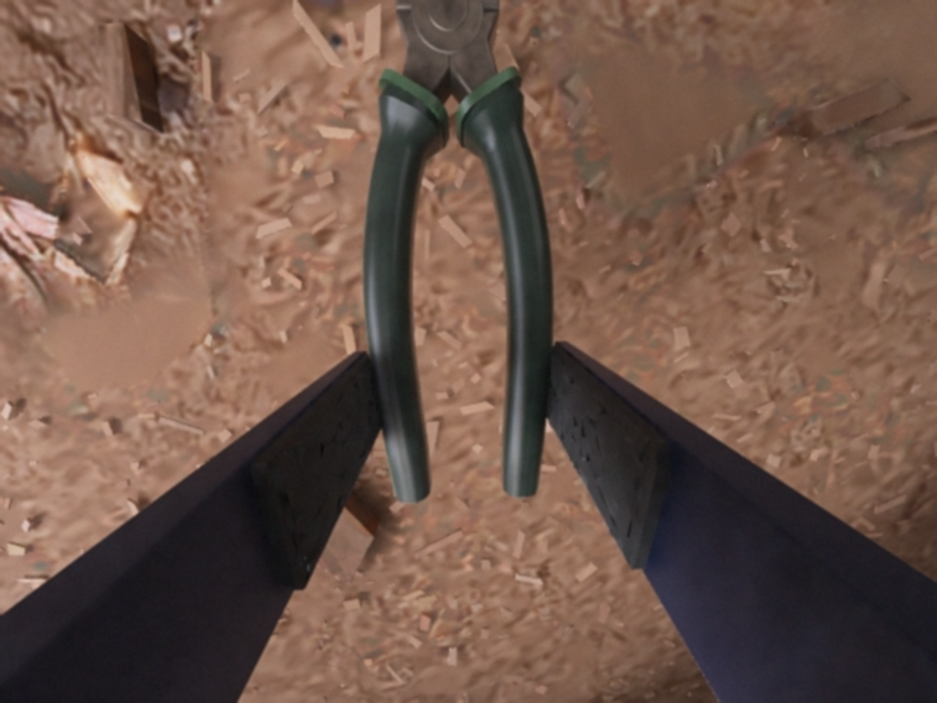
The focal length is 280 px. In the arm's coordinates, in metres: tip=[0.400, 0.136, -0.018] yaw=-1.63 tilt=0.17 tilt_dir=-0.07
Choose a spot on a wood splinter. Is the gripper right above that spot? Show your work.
Wood splinter: at (927, 123)
Spot straight below the gripper: (463, 354)
Gap right in the picture ≈ 0.242 m
Gap up in the picture ≈ 0.107 m
Picture right, in the arm's axes = (cos(yaw), sin(yaw)) = (cos(-1.63), sin(-1.63)) = (-0.059, -0.998)
Picture up, in the arm's axes = (-sin(yaw), cos(yaw)) = (0.998, -0.059)
Move = gap right · picture right + gap up · picture up = 0.242 · (-0.059, -0.998) + 0.107 · (0.998, -0.059) = (0.093, -0.248) m
Goal = tip + move = (0.400, 0.136) + (0.093, -0.248) = (0.493, -0.112) m
Distance to move = √(0.093² + (-0.248)²) = 0.265 m
Lined up (within 0.02 m)? 0.265 ≥ 0.02, so no
